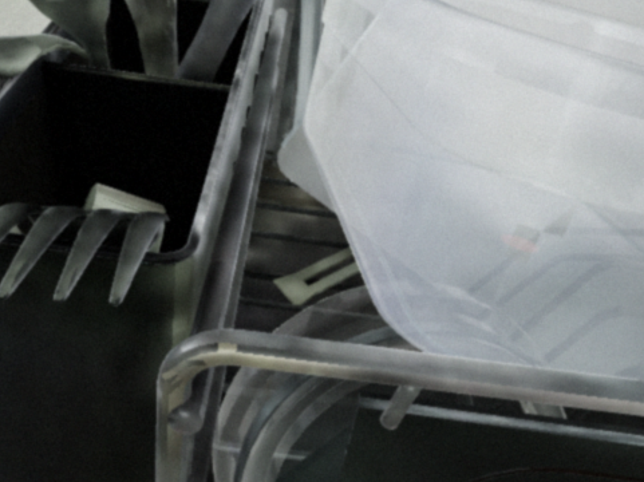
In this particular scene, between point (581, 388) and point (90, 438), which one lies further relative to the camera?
point (90, 438)

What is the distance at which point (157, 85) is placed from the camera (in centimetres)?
21.3

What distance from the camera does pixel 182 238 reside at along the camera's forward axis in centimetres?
24.4

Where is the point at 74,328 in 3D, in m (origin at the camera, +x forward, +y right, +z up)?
(0.149, -0.050, -0.018)

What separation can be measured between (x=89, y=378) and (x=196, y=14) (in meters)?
0.163

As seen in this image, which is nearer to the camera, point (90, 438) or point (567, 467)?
point (567, 467)

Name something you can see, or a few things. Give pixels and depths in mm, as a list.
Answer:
- pale utensil (293, 281): 290 mm

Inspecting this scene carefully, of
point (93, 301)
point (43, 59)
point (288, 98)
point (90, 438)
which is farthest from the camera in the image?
point (288, 98)

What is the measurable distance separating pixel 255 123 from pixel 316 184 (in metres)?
0.068

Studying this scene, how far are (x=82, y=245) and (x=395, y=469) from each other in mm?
71

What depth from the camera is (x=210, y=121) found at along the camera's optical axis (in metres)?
0.219

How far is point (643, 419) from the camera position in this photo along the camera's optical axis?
332 millimetres

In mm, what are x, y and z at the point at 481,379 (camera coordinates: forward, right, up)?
(119, 25, -22)

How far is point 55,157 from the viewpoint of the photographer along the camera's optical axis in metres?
0.227

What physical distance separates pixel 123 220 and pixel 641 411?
0.305 feet

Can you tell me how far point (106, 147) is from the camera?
0.737 ft

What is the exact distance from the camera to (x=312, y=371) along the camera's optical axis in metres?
0.118

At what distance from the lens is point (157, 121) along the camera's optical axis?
0.219 metres
